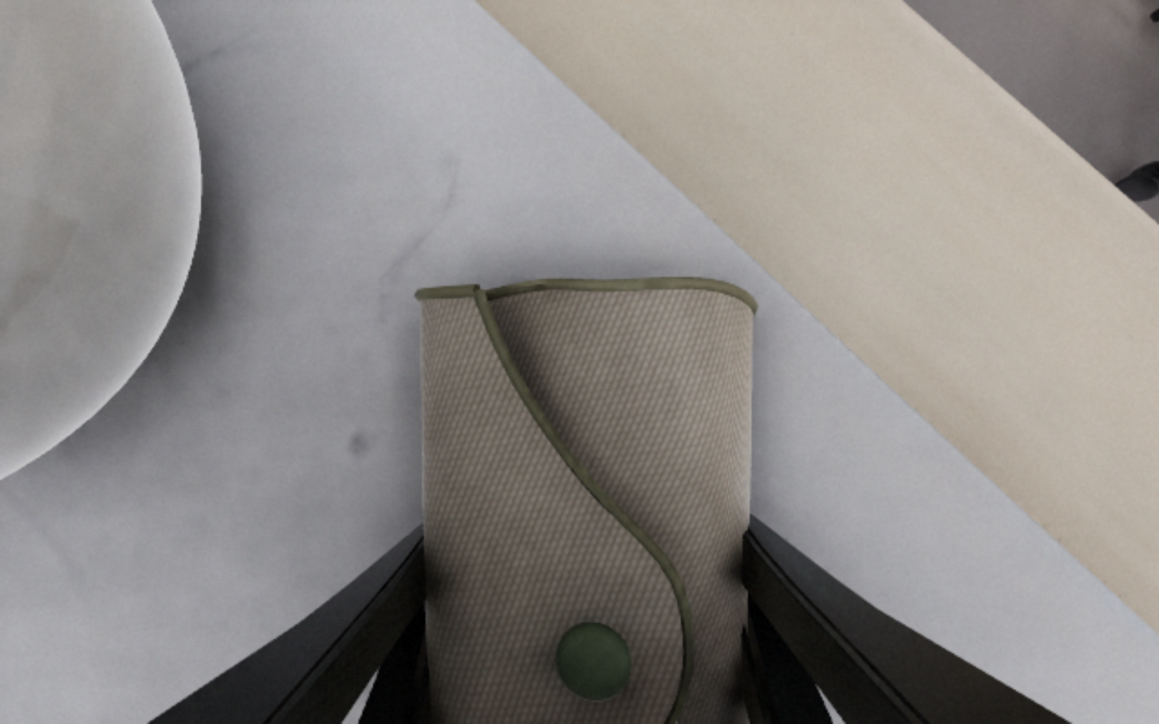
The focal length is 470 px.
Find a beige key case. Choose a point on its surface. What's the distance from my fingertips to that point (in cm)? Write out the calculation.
Where the fingertips would meet: pixel (583, 542), depth: about 9.7 cm
Beige key case: pixel (542, 571), depth: about 7.6 cm
Forward = object depth - fingertip depth = 7.6 - 9.7 = -2.1 cm
Right of the fingertips: about -0.7 cm
Down from the fingertips: about -0.3 cm
Distance = sqrt(forward^2 + right^2 + down^2) = sqrt((-2.1)^2 + (-0.7)^2 + (-0.3)^2) = 2.2 cm
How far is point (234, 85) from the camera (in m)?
0.11
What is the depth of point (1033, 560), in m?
0.10
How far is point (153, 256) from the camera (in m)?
0.08
